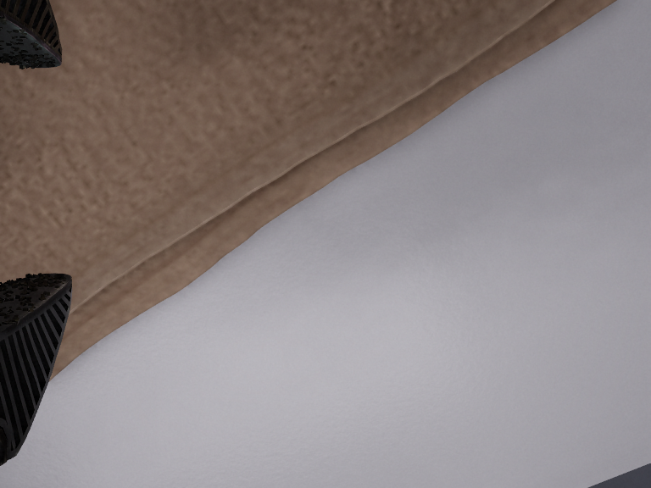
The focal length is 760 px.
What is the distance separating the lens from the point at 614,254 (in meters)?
0.29

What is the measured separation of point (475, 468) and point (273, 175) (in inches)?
6.66

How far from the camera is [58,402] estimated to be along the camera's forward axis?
303 mm

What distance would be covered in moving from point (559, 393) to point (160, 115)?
0.20 meters

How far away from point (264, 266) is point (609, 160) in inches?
5.11

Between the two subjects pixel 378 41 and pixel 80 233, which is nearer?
pixel 378 41

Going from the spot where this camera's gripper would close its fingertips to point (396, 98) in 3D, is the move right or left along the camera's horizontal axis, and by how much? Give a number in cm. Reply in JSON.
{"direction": "right", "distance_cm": 9.3}

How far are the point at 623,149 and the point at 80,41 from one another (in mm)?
186

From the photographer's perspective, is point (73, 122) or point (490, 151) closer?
point (73, 122)

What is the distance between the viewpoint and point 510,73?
0.830 ft

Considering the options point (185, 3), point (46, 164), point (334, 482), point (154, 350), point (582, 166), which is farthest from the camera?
point (334, 482)

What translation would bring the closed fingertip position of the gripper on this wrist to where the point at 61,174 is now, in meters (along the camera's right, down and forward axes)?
(-0.016, -0.004, 0.049)

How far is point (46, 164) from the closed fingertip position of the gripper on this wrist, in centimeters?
5.2

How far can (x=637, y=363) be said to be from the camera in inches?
12.40

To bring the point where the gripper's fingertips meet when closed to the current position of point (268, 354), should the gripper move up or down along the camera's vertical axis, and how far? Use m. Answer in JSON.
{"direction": "down", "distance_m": 0.062}

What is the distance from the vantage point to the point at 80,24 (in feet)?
0.75

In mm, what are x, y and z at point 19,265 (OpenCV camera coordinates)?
(-106, 7, 263)

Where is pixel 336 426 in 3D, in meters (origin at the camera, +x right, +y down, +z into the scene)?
(0.004, 0.077, 0.319)

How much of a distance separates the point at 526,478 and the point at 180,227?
0.643 feet

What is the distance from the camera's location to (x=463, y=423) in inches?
12.74

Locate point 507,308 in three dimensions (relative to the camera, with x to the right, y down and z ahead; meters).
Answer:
(0.071, 0.025, 0.297)

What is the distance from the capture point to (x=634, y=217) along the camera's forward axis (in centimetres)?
28.2

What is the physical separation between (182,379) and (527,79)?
17.2cm

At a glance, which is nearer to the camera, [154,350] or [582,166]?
[582,166]

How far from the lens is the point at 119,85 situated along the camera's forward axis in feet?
0.78

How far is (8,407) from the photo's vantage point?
0.15 m

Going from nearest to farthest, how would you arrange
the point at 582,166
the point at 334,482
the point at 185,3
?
the point at 185,3, the point at 582,166, the point at 334,482
